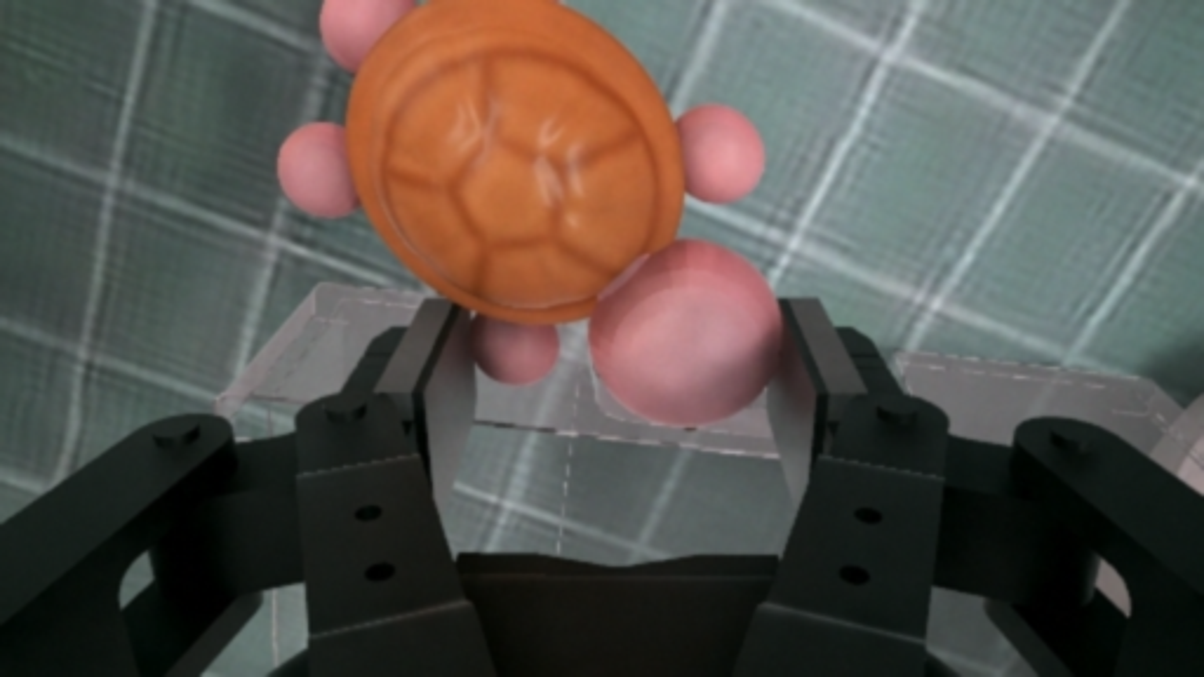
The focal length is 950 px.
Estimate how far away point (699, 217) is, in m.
0.224
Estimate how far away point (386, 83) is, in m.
0.131
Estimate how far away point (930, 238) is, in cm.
22.4
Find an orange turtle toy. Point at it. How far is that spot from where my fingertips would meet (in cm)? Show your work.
Where the fingertips would meet: at (621, 361), depth: about 15.5 cm
Orange turtle toy: at (502, 139), depth: about 12.5 cm
Forward = object depth - fingertip depth = 12.5 - 15.5 = -3.0 cm
Right of the fingertips: about -1.6 cm
Down from the fingertips: about -3.0 cm
Straight-line distance = sqrt(forward^2 + right^2 + down^2) = sqrt((-3.0)^2 + (-1.6)^2 + (-3.0)^2) = 4.5 cm
